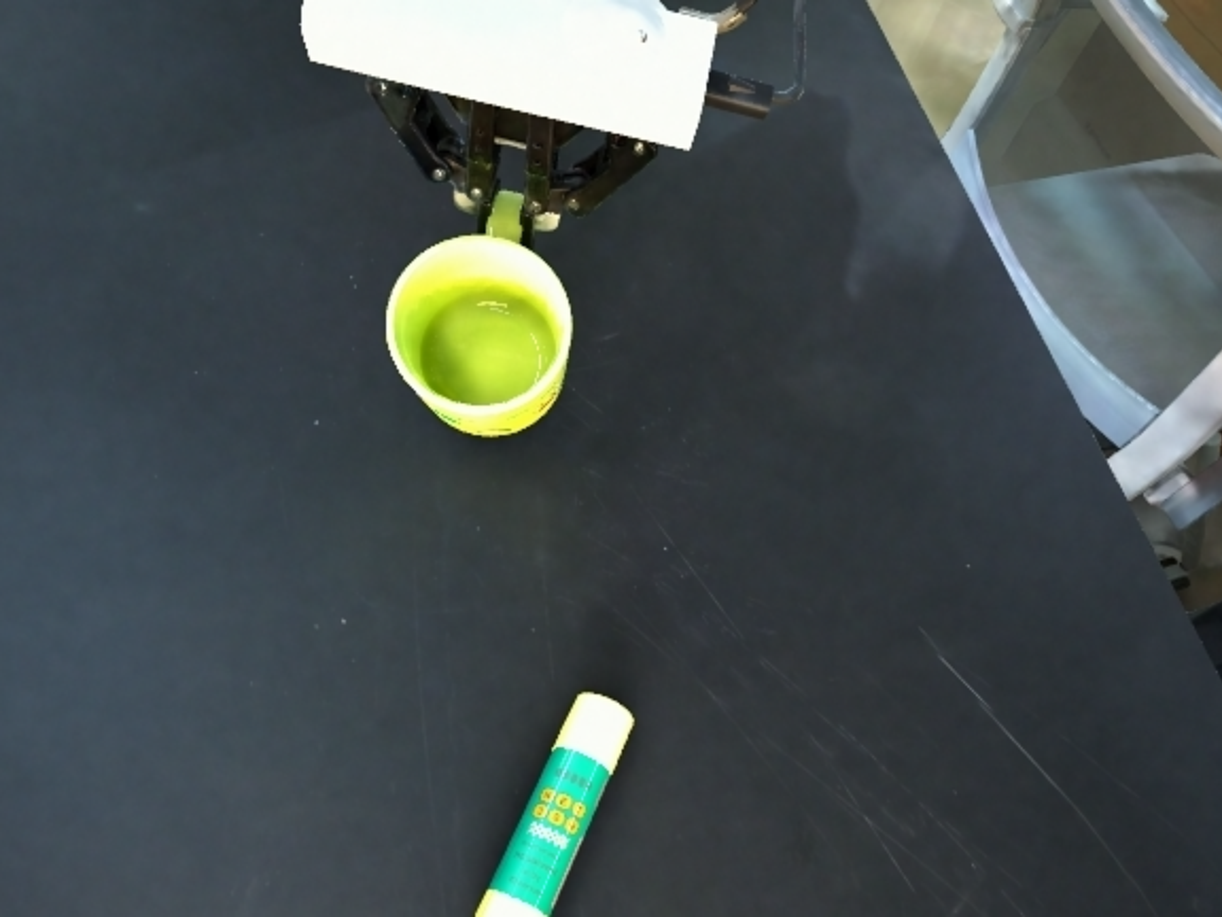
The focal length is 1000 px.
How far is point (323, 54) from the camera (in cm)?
33.0
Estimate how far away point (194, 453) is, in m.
0.539
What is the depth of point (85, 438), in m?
0.532
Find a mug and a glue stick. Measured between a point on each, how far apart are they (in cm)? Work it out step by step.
Mug: at (455, 332), depth ≈ 55.4 cm
Glue stick: at (535, 884), depth ≈ 43.2 cm
Gap across the image ≈ 26.0 cm
Depth gap = 55.4 - 43.2 = 12.2 cm
Total distance = √(gap across the image² + depth gap²) = √(26.0² + 12.2²) = 28.7 cm
